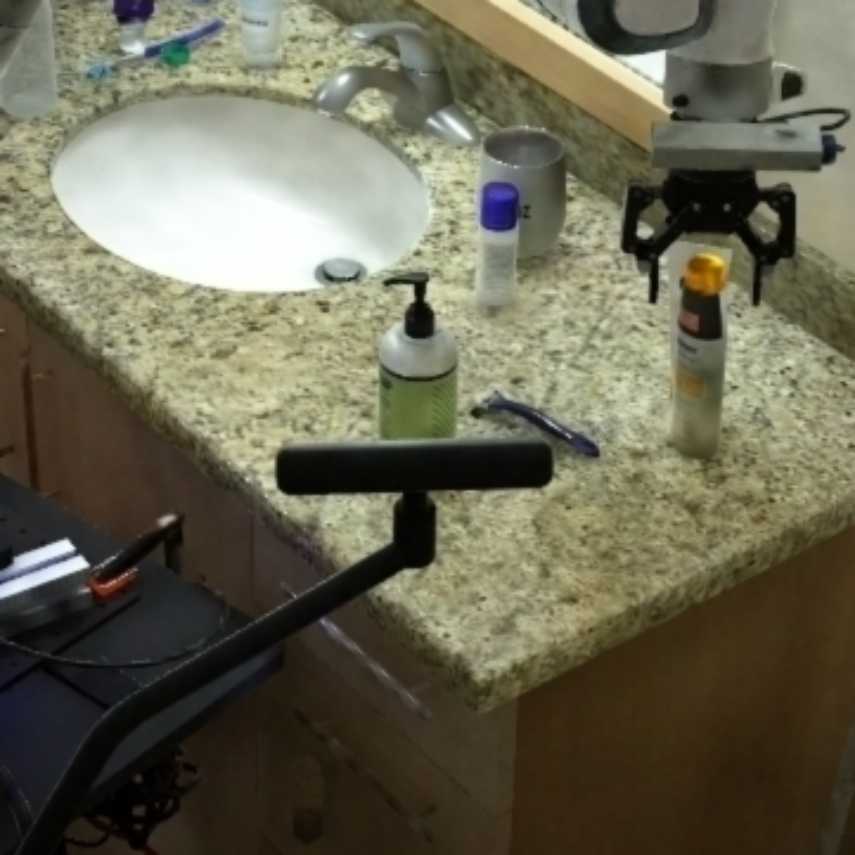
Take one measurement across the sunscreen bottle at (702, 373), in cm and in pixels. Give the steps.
True size ≈ 4.6 cm
Opposite edges: (672, 372), (724, 374)
Size in pixels = √((724 − 672)² + (374 − 372)²) = 52 px
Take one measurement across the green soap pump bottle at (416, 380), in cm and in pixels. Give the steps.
True size ≈ 6.6 cm
Opposite edges: (378, 380), (457, 380)
Size in pixels = 457 − 378 = 79 px
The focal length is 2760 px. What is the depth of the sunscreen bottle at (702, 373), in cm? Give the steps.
Depth = focal length × true size / size in pixels = 2760 × 4.6 / 52 = 244.2 cm
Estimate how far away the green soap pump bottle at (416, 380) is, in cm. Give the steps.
Depth = focal length × true size / size in pixels = 2760 × 6.6 / 79 = 230.6 cm
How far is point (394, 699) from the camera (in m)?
2.357
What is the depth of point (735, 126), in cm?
221.4
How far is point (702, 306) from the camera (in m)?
2.324
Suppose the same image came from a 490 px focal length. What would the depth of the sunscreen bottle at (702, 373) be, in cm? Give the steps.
Depth = focal length × true size / size in pixels = 490 × 4.6 / 52 = 43.3 cm
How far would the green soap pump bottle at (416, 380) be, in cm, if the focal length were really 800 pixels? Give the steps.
Depth = focal length × true size / size in pixels = 800 × 6.6 / 79 = 66.8 cm
